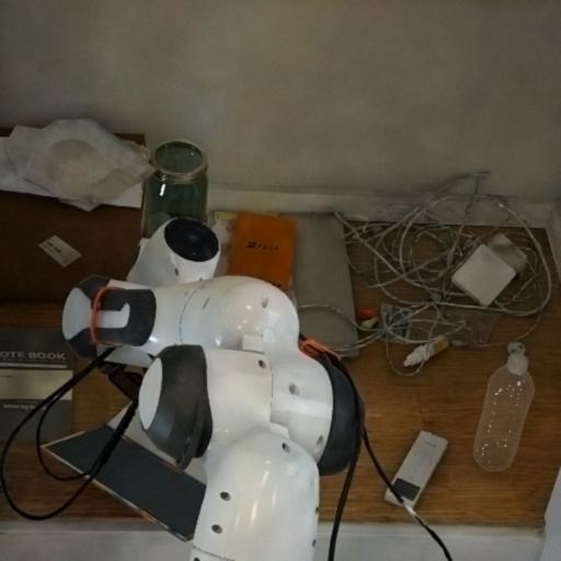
Question: is pixel 283,128 further away than 4 meters from cam
Answer yes or no.
Answer: no

Question: Which of the clear bottle near 499,439 and the tangled white cables near 471,247 is at the front, depth-wise?
Answer: clear bottle

Question: I need to know which is nearer the camera, pixel 19,556 or the white power adapter near 482,263.
Answer: pixel 19,556

Question: What depth does the camera see pixel 395,408 at? Give it in m. Digits only.
Answer: 2.25

